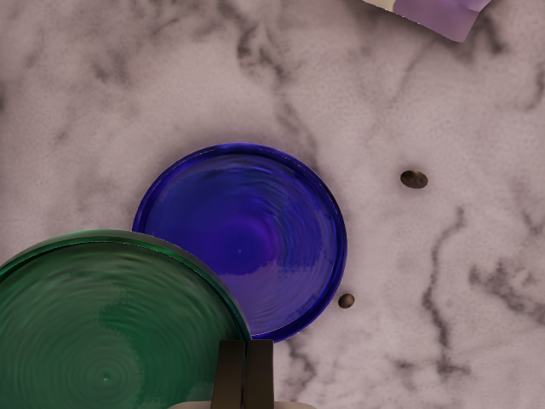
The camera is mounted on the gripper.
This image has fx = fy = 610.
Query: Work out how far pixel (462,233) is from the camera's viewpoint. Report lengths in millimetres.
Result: ~254 millimetres
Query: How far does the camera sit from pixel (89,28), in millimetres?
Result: ~229 millimetres
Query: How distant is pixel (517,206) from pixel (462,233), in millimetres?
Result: ~24 millimetres
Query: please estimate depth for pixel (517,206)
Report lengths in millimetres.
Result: ~251 millimetres
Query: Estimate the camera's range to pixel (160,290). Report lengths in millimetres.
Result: ~169 millimetres
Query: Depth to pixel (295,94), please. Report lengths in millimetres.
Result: ~237 millimetres
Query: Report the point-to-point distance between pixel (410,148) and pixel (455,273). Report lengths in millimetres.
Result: ~58 millimetres
